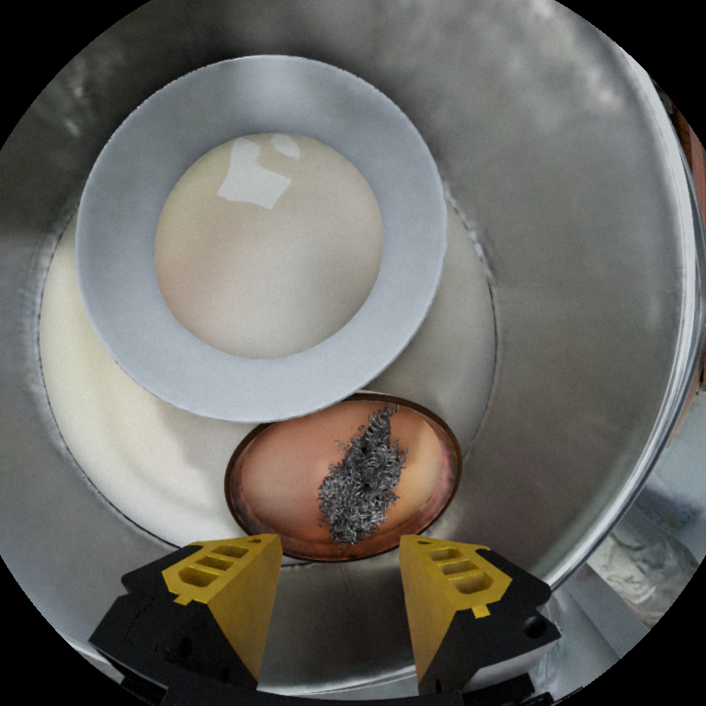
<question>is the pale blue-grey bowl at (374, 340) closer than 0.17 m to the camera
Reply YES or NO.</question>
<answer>YES</answer>
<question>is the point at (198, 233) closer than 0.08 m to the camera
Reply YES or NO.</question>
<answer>NO</answer>
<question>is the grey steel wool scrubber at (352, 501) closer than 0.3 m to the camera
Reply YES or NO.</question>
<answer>YES</answer>
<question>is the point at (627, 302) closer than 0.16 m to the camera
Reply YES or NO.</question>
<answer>YES</answer>
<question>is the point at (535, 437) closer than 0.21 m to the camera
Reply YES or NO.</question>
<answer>YES</answer>
